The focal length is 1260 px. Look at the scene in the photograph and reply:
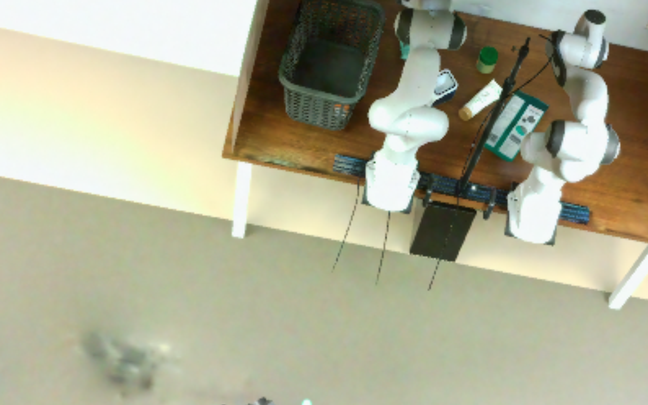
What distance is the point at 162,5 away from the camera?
16.584 ft

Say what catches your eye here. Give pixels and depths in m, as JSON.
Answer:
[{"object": "white tube", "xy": [492, 95], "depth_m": 4.556}, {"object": "grey plastic basket", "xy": [307, 98], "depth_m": 4.249}]

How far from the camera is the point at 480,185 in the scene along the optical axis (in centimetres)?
437.3

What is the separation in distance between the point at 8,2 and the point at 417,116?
2.095 meters

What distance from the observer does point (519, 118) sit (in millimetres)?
4529

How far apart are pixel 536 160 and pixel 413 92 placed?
461 millimetres

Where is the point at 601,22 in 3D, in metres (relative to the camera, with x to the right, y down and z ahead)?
(0.867, -0.564, 3.933)

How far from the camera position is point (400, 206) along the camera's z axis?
426.6cm

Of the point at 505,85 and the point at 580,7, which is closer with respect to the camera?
the point at 505,85

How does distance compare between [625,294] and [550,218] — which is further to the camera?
[625,294]

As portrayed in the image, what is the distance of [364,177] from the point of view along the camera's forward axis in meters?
4.357

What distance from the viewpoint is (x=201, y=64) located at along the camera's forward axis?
5367 millimetres

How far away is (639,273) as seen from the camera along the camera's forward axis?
4.764 metres

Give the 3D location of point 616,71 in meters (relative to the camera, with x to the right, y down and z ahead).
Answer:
(1.089, -0.490, 4.693)

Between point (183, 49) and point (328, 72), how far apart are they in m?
0.999

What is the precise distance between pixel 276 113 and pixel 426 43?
80.1 centimetres

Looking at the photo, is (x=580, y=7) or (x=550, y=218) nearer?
(x=550, y=218)

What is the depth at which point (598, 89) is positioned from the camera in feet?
12.170
